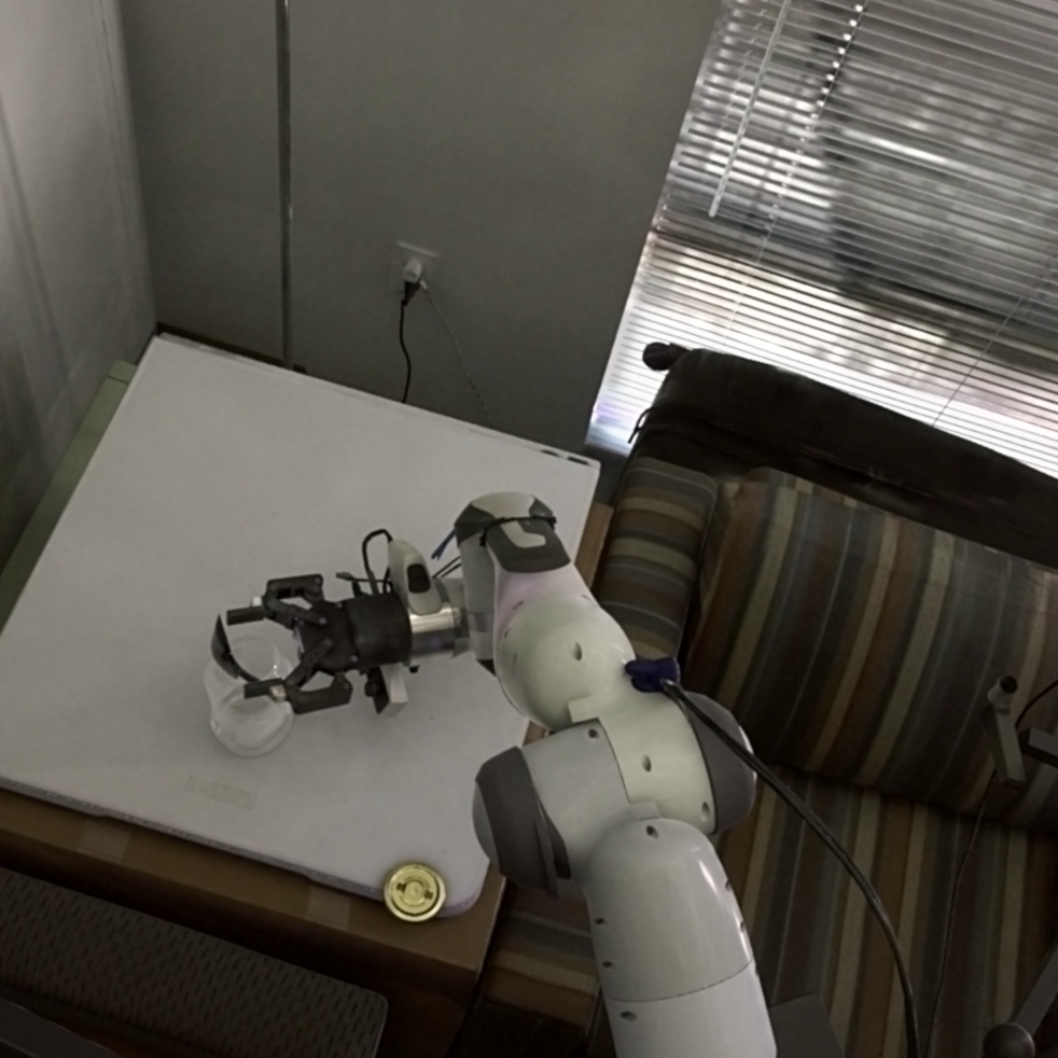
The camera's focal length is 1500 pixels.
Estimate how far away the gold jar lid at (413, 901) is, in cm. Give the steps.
Physical size: about 6.6 cm
Edge pixels: (413, 861), (413, 924)
Size in the image = 924 - 861 = 63 px
Distance from the camera = focal length * physical size / size in the image = 1500 * 6.6 / 63 = 157.1 cm
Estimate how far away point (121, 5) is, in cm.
201.5
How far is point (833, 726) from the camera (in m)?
1.926
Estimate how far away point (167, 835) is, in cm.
164.6
